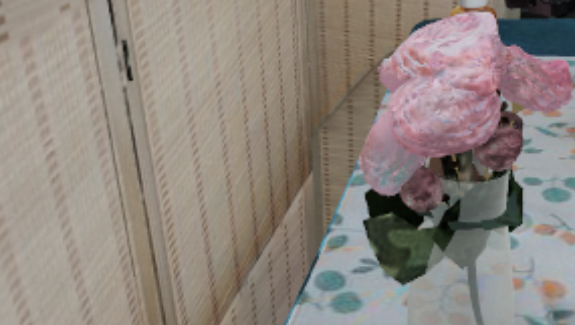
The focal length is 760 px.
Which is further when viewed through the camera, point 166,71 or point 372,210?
point 166,71

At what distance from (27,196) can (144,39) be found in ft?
0.79

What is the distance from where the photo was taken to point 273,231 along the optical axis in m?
1.20

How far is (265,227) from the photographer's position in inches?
46.00

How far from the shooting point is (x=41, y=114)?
667mm

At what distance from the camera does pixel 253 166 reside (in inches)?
43.31

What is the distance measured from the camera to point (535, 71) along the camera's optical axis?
505mm

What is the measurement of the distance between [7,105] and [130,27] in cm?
20.5

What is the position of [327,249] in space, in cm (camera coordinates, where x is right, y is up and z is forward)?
(4.2, -9.3, 81.5)

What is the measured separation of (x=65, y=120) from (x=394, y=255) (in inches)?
13.39

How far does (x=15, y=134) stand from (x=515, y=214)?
40.7 cm

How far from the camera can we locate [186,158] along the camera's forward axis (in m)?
0.92

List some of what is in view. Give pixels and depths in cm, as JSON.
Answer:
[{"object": "pink flower bouquet", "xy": [465, 97], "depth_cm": 47.6}]

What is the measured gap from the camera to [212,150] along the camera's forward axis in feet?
3.22

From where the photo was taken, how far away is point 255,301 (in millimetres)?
1167

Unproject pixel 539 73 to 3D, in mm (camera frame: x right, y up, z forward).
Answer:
(162, 57, 505)
